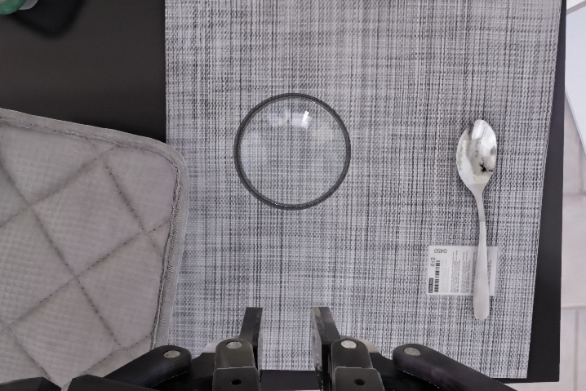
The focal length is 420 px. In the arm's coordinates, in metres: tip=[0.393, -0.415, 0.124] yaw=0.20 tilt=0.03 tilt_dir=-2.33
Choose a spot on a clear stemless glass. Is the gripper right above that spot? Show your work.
Clear stemless glass: at (299, 133)
Spot straight below the gripper: (285, 236)
Error right in the picture ≈ 0.012 m
Error up in the picture ≈ 0.091 m
Picture right, in the arm's axes = (cos(yaw), sin(yaw)) = (cos(0.20), sin(0.20)) = (0.980, 0.199)
Picture up, in the arm's axes = (-sin(yaw), cos(yaw)) = (-0.199, 0.980)
Move = error right · picture right + error up · picture up = 0.012 · (0.980, 0.199) + 0.091 · (-0.199, 0.980) = (-0.006, 0.092) m
Goal = tip + move = (0.393, -0.415) + (-0.006, 0.092) = (0.387, -0.323) m
Length of the move = √((-0.006)² + 0.092²) = 0.092 m
Lined up (within 0.02 m)? 0.092 ≥ 0.02, so no
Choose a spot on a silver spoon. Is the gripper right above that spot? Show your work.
Silver spoon: at (474, 153)
Spot straight below the gripper: (285, 236)
Error right in the picture ≈ 0.162 m
Error up in the picture ≈ 0.075 m
Picture right, in the arm's axes = (cos(yaw), sin(yaw)) = (cos(0.20), sin(0.20)) = (0.980, 0.199)
Picture up, in the arm's axes = (-sin(yaw), cos(yaw)) = (-0.199, 0.980)
Move = error right · picture right + error up · picture up = 0.162 · (0.980, 0.199) + 0.075 · (-0.199, 0.980) = (0.144, 0.106) m
Goal = tip + move = (0.393, -0.415) + (0.144, 0.106) = (0.537, -0.309) m
Length of the move = √(0.144² + 0.106²) = 0.179 m
Lined up (within 0.02 m)? 0.179 ≥ 0.02, so no
